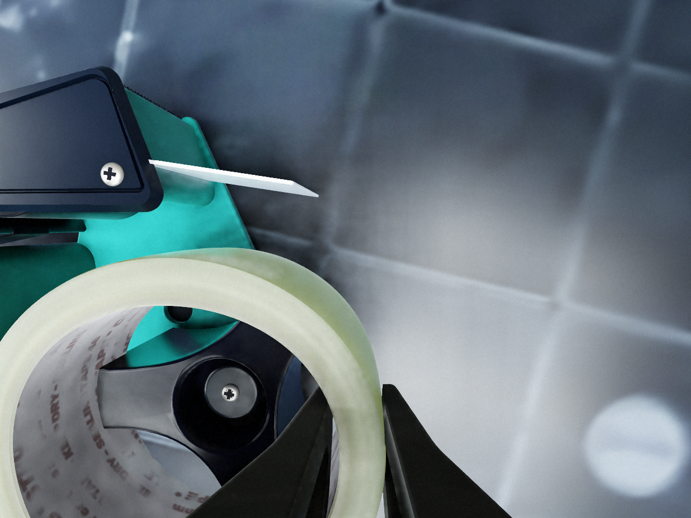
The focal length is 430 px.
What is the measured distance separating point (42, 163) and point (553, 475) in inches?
8.87

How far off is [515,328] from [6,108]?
0.19m

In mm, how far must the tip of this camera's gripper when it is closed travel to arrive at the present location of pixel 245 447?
47

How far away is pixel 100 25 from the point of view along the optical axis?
18.2 centimetres

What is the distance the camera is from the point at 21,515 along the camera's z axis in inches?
3.95

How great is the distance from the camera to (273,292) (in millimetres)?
95

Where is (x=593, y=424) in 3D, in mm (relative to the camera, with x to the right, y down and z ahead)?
(108, 72, 186)

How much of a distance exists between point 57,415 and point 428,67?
0.18 meters

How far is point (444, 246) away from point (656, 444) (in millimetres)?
126

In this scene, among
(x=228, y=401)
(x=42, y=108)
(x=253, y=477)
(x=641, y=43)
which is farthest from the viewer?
(x=641, y=43)

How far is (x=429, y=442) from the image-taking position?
79 mm

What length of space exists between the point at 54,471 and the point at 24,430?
0.053ft

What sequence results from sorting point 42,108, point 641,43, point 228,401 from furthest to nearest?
point 641,43
point 228,401
point 42,108

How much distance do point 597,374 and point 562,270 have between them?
4.8 cm

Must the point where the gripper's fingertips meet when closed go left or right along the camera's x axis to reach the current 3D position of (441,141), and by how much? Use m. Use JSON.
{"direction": "right", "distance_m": 0.037}

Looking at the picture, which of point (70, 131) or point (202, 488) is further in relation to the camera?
point (202, 488)

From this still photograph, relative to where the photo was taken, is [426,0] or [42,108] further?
[426,0]

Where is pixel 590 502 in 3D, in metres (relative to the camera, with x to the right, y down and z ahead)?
(0.108, 0.107, 0.188)

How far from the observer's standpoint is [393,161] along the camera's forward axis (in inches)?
7.12

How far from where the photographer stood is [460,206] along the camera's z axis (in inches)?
7.12

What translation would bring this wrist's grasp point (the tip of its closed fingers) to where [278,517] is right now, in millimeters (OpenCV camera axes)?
(-12, -3, -57)

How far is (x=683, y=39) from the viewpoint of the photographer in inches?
6.76

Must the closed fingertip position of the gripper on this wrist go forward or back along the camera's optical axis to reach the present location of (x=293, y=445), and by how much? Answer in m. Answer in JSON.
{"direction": "back", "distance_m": 0.037}

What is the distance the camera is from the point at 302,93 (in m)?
0.18

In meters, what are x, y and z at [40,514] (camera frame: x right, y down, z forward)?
(-0.074, 0.062, 0.103)

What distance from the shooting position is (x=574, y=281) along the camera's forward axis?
7.13 inches
